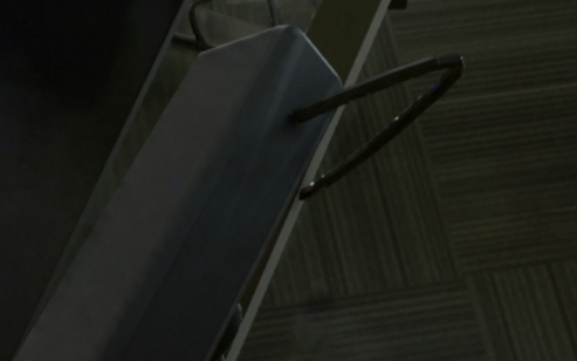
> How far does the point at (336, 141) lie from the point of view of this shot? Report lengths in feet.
6.8 feet
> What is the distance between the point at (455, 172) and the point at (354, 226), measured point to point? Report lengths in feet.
0.5 feet
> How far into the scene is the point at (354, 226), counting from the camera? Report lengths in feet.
6.6 feet
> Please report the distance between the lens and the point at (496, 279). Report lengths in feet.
6.5 feet
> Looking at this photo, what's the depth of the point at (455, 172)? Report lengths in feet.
6.8 feet
